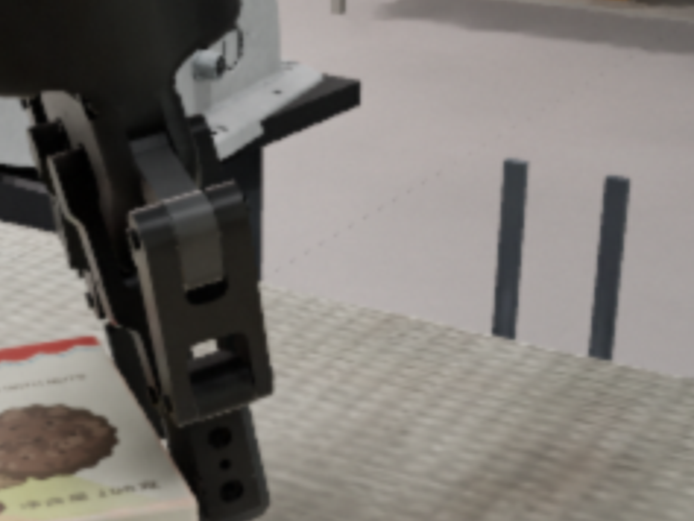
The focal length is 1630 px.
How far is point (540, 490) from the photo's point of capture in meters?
0.499

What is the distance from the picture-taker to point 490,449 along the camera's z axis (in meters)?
0.523

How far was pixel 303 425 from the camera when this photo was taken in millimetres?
534

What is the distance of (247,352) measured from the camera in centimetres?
37.7

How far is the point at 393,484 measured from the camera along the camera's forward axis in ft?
1.638

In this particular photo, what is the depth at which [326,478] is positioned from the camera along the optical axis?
19.75 inches

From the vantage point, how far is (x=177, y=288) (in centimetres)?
35.7

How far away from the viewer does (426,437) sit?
0.529 m
